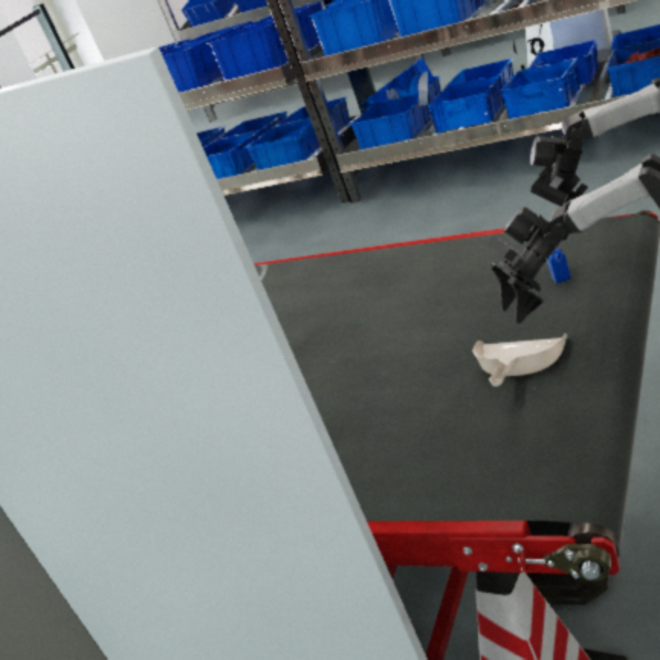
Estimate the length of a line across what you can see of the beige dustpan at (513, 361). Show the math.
Physical span ≈ 19.5 cm
Opposite edges: (479, 364), (559, 357)
Span in pixels = √((559 − 479)² + (364 − 357)²) = 80 px
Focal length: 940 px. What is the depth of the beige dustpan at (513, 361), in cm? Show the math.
Distance from the camera = focal length × physical span ÷ span in pixels = 940 × 19.5 ÷ 80 = 229.1 cm
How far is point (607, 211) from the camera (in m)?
2.03
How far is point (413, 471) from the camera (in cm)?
215.2
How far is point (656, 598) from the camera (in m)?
2.62
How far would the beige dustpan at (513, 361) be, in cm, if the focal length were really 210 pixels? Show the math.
Distance from the camera = focal length × physical span ÷ span in pixels = 210 × 19.5 ÷ 80 = 51.2 cm
